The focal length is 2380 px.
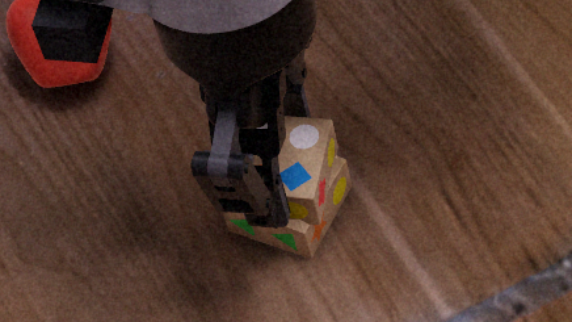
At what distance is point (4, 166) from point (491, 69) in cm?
26.5

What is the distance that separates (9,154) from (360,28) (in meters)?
0.201

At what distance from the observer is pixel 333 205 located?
3.982 feet

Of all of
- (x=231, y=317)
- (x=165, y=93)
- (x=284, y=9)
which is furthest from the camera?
(x=165, y=93)

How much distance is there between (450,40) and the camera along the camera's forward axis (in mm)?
1275

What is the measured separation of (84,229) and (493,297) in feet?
0.720

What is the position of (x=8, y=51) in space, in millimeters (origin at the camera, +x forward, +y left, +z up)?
(1318, 154, 60)

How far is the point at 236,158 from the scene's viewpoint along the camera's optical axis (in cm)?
108.6

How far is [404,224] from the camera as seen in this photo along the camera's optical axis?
3.978ft

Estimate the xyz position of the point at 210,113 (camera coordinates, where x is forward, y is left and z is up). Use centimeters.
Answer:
(109.5, 3.5, 2.2)

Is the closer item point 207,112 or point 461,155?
point 207,112

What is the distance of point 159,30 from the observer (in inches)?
42.35

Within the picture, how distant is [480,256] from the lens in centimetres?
119.4

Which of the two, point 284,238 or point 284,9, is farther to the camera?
point 284,238

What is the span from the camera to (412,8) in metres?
1.292

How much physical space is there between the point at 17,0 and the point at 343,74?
178 mm

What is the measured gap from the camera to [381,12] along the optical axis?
1293mm

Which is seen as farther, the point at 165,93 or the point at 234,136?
the point at 165,93

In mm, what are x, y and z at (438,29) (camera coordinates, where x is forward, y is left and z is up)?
(1281, -82, 71)

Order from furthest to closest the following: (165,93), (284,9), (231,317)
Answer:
1. (165,93)
2. (231,317)
3. (284,9)

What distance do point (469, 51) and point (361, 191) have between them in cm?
10.3

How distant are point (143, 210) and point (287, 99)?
10.8cm

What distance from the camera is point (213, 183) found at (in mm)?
1098
